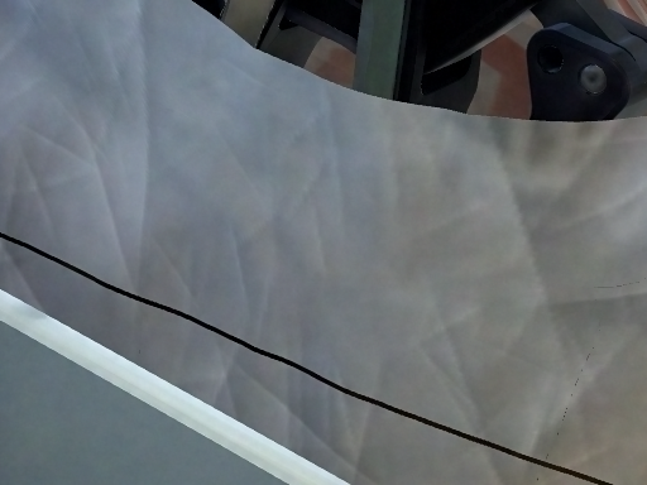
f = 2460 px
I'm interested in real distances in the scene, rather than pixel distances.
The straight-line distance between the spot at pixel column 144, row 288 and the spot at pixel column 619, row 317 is 4.0 in.
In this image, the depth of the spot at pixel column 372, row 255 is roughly 17.5 in.
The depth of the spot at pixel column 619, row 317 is 16.8 in.
